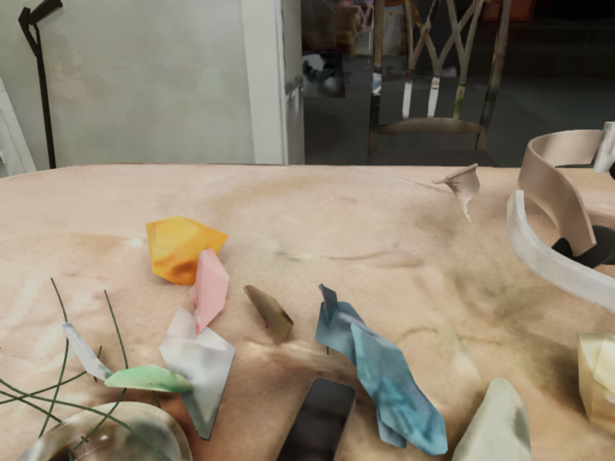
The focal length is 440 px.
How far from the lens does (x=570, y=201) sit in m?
0.229

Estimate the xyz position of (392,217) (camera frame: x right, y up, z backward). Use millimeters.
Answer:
(79, 12, -405)

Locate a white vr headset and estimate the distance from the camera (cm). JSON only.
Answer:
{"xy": [595, 286], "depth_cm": 21.2}

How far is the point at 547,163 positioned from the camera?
0.258 m

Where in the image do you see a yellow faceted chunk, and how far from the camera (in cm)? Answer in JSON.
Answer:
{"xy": [176, 255], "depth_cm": 30.5}

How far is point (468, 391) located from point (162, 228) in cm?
21.2

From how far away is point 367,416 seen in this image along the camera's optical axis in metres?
0.233

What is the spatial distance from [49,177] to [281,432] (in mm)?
414

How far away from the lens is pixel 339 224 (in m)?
0.397

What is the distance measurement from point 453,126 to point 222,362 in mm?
1312

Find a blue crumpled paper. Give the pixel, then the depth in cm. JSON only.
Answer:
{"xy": [391, 370], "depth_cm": 21.4}

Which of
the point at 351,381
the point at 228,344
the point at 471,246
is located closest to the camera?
the point at 351,381

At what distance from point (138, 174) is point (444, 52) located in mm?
1121

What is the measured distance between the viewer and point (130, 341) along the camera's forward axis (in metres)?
0.282

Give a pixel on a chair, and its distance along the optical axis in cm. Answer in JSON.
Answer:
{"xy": [395, 130], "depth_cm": 140.8}

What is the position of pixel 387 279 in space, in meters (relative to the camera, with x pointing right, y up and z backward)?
(0.060, -0.037, -0.330)

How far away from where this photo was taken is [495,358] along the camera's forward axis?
26.5 centimetres

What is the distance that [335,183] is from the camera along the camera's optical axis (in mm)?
465

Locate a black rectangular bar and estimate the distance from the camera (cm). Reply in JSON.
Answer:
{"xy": [304, 439], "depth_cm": 20.1}

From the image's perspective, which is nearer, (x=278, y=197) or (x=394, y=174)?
(x=278, y=197)

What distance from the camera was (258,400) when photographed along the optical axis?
0.798 feet

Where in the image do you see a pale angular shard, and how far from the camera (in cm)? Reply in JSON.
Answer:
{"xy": [182, 353], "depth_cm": 27.0}

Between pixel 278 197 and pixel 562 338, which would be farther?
pixel 278 197
